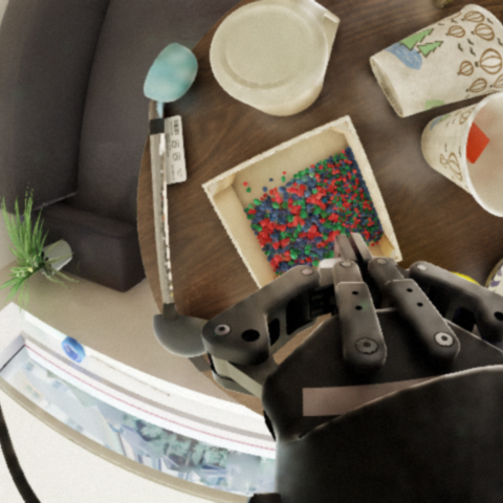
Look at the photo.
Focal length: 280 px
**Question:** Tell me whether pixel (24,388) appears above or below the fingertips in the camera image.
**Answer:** below

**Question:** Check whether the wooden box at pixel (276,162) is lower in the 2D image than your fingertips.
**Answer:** no

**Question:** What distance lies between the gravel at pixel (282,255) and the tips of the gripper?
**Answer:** 13.3 cm

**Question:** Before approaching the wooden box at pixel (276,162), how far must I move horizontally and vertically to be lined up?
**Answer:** 5.0 cm to the left; 3.4 cm up

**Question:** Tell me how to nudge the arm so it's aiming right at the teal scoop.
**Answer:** 14.5 cm to the left; 12.5 cm up

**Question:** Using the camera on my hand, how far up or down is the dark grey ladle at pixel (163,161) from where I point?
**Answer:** 4.2 cm up

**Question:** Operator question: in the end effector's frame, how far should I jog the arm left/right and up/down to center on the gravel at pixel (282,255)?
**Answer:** 4.4 cm to the left; 6.1 cm down

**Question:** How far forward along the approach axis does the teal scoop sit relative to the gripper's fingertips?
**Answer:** 8.2 cm

